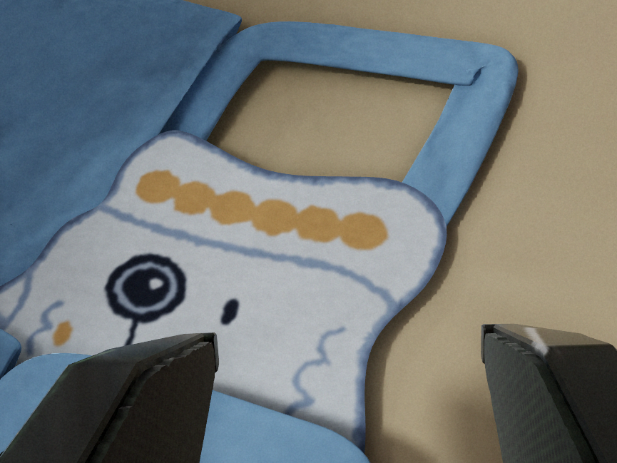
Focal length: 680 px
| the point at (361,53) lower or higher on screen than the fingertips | higher |
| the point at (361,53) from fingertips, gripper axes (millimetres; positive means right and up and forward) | 1, 33, 101 |
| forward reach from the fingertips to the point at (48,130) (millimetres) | 94 |
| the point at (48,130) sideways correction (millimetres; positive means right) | -84 |
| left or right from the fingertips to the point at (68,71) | left |
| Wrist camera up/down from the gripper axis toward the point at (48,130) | up |
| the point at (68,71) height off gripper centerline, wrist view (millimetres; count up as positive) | 27 |
